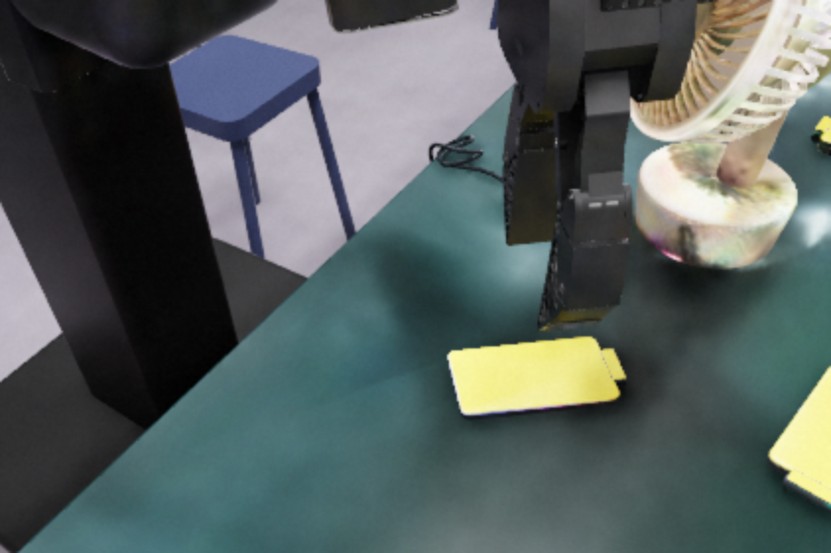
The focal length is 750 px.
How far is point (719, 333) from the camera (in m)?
0.485
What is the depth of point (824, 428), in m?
0.415
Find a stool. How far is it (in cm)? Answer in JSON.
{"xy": [229, 71], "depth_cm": 143.0}
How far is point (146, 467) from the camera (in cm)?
44.8
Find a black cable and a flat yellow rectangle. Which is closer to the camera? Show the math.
Black cable: at (453, 164), depth ≈ 63.9 cm
Flat yellow rectangle: at (564, 372), depth ≈ 46.0 cm
Depths: 46.0 < 63.9
Answer: flat yellow rectangle
